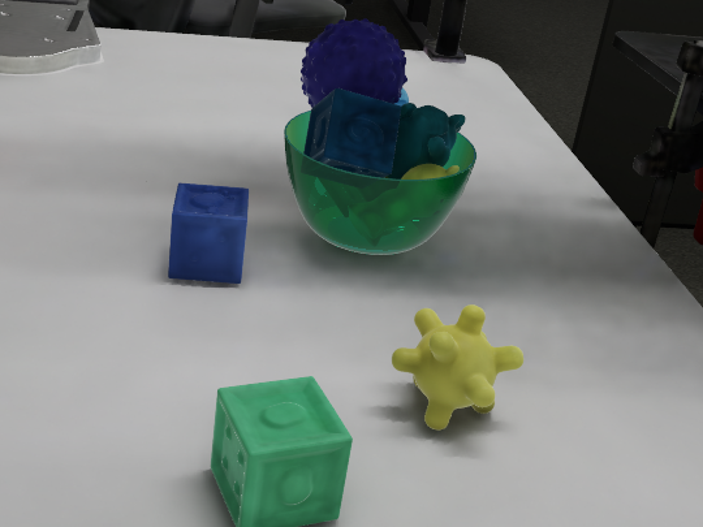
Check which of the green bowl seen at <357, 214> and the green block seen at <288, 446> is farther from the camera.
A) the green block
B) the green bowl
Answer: B) the green bowl
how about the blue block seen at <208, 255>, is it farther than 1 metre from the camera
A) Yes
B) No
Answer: B) No
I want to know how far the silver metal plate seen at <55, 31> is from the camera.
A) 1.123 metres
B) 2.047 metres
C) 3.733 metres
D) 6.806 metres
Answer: A) 1.123 metres
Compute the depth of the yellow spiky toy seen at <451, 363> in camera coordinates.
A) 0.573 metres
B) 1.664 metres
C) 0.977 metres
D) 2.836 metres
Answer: A) 0.573 metres
